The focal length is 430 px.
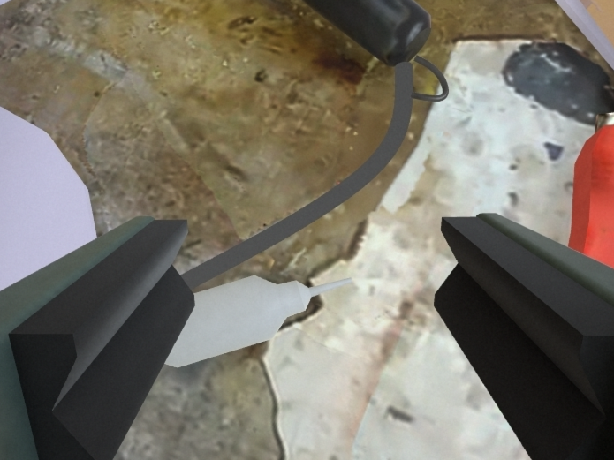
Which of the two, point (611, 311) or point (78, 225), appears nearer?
point (611, 311)

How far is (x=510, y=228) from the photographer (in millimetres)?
82

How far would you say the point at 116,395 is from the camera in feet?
0.198

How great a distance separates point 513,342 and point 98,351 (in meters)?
0.064

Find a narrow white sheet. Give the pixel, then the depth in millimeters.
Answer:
[610,56], 212 millimeters

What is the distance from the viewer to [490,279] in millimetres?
71

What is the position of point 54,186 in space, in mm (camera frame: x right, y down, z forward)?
(-122, -21, 200)

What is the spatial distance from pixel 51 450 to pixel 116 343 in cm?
1.8

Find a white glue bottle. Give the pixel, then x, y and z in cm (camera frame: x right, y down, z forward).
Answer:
[248,300], at (-2.3, 2.7, 16.3)

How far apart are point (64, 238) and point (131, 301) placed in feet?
0.503

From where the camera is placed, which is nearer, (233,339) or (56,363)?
(56,363)

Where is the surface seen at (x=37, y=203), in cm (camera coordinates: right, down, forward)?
(-12.9, -1.3, 19.7)

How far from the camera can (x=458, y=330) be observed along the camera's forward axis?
0.084 meters

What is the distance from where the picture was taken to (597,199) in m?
0.181

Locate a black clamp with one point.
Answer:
(367, 13)

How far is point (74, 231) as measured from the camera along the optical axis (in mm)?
194

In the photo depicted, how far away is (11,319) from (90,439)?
0.060ft

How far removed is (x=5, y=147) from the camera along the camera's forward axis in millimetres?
205

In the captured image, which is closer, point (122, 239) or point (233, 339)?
point (122, 239)

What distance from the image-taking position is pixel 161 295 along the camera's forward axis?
0.086m
